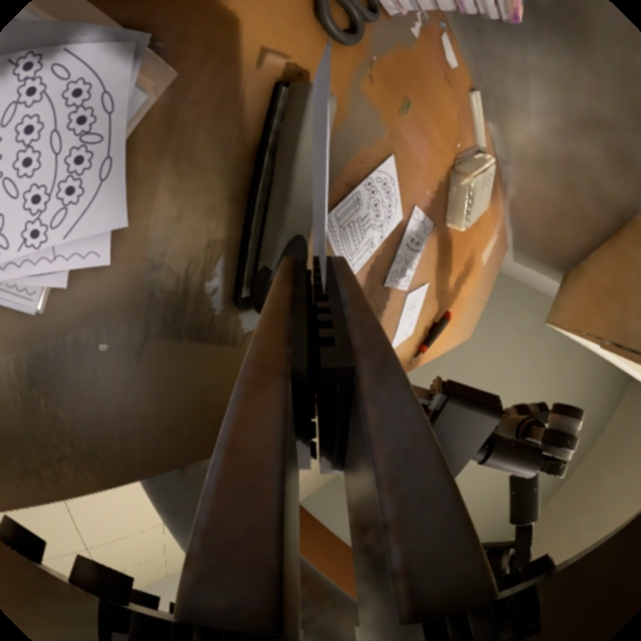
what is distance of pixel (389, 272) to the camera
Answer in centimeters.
39.2 cm

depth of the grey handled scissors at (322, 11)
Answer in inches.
5.0 in

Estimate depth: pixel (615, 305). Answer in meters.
0.403 m

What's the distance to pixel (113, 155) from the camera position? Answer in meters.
0.099 m

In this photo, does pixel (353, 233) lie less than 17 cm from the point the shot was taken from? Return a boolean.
false

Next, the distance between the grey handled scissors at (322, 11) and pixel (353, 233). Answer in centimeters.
21.0 cm

